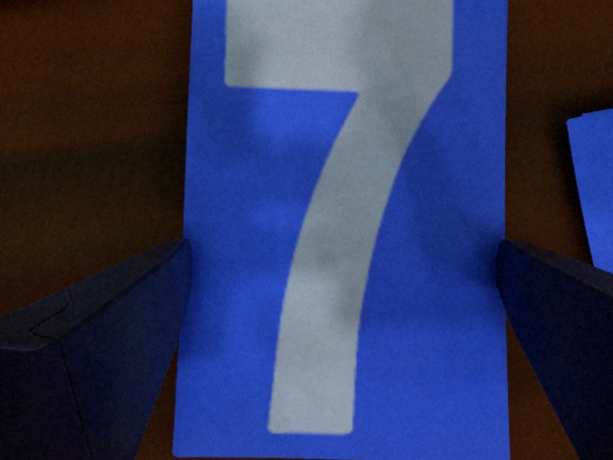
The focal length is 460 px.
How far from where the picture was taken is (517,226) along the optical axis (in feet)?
0.529

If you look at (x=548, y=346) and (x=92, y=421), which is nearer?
(x=92, y=421)

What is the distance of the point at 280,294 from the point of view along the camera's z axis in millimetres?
110

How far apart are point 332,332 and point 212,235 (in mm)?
37

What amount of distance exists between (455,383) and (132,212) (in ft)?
0.385

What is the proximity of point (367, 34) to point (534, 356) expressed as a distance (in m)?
0.083

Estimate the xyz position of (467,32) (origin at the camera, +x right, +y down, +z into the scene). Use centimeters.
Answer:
(4.0, -4.9, 11.5)

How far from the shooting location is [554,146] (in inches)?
6.45

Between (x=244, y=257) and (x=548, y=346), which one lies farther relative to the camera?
(x=244, y=257)

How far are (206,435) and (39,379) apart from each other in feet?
0.192

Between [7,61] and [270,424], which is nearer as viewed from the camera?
[270,424]

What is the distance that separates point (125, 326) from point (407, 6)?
9.8 centimetres

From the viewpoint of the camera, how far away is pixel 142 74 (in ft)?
0.543

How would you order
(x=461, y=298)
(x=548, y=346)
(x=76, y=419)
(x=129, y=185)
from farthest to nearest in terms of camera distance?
(x=129, y=185)
(x=461, y=298)
(x=548, y=346)
(x=76, y=419)

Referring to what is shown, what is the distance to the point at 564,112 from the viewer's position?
16.5cm

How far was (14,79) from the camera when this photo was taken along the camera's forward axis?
16.5 cm

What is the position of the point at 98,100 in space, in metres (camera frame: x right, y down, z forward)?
(-0.074, -0.046, 0.165)

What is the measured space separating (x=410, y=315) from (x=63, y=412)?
0.075 m

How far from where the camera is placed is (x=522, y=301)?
98 millimetres

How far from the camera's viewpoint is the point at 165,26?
167 millimetres

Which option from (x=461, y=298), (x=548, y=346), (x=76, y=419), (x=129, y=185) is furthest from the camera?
(x=129, y=185)

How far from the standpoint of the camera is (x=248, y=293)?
110 millimetres

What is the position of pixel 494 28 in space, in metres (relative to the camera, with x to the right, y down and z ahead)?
(0.047, -0.050, 0.115)
